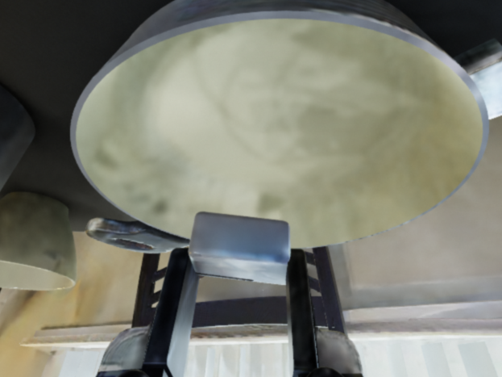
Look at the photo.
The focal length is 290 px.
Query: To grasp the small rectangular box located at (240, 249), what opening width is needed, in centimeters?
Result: roughly 3.5 cm
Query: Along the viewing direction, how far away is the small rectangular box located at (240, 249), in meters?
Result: It's 0.097 m away.
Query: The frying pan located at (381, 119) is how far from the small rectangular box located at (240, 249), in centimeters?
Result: Around 19.9 cm.
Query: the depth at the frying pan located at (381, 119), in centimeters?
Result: It's about 25.1 cm away.
